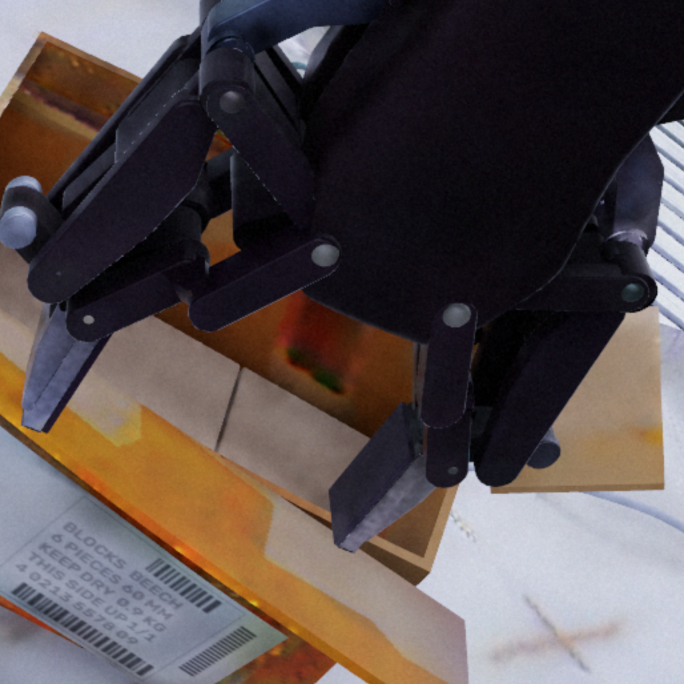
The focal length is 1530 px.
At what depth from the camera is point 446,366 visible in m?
0.33

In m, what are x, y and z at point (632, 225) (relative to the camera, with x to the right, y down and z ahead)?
(0.063, -0.025, 0.337)

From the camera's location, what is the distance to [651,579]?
28.71 inches

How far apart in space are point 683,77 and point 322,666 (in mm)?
282

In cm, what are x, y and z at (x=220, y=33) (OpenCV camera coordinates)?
(-2.4, -6.1, 29.9)

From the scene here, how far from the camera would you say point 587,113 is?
0.29 metres

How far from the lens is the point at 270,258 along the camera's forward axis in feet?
1.02

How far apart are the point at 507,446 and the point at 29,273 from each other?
0.12 meters

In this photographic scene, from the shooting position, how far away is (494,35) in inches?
11.05

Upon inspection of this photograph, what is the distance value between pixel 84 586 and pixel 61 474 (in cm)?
5.4

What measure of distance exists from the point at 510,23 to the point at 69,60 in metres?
0.26

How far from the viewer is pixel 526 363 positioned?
0.35 m

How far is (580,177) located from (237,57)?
71 mm

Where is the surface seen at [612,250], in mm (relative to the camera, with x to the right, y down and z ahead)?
(58, -20, 333)

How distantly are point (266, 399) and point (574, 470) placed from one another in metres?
0.13

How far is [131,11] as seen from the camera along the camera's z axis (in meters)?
0.78

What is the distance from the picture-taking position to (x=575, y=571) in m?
0.70

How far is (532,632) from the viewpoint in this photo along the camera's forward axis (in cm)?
66.4
